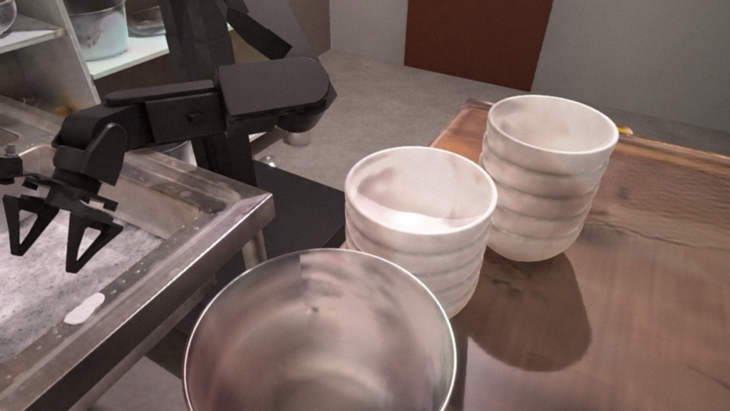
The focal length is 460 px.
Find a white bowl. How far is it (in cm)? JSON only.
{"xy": [438, 200], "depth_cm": 40.2}
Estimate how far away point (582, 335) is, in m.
0.409
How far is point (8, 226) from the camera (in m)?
0.593
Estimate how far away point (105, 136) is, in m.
0.596
